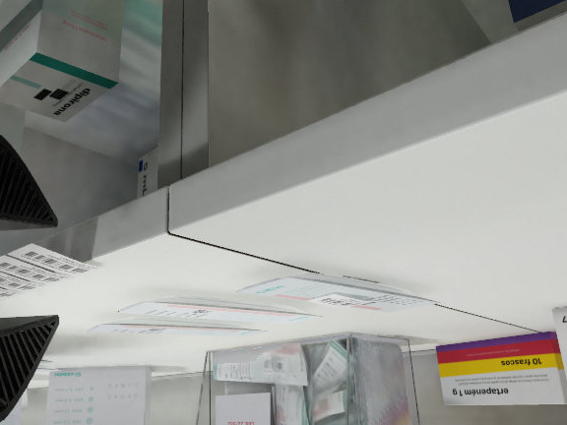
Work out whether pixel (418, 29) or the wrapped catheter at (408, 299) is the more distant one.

pixel (418, 29)

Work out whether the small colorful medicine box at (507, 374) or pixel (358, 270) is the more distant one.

small colorful medicine box at (507, 374)

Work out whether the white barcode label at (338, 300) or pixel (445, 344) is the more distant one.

pixel (445, 344)

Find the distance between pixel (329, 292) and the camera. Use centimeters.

26.1

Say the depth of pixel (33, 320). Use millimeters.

167

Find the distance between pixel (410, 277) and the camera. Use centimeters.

27.9

